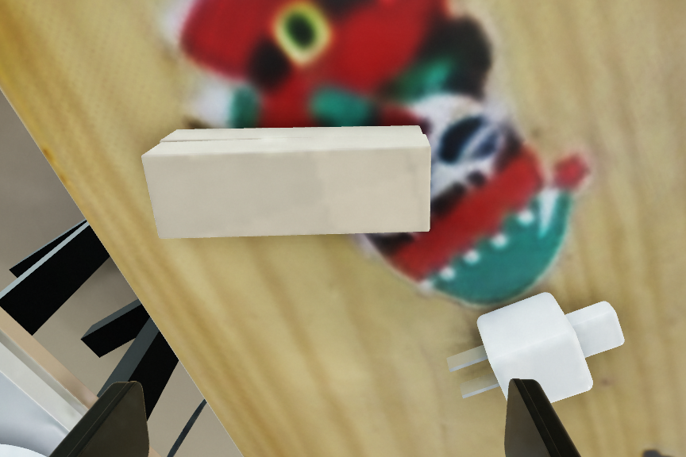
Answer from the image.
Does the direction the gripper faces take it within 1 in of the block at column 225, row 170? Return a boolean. false
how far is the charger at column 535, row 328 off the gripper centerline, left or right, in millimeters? right: 64 mm
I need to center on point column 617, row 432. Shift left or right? right
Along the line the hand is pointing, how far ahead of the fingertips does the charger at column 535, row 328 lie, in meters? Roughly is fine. 0.03 m
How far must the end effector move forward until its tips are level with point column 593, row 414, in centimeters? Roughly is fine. 6 cm
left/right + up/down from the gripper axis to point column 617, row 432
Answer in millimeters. right: 111 mm, down: 56 mm
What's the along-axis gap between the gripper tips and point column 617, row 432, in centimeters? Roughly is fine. 6 cm
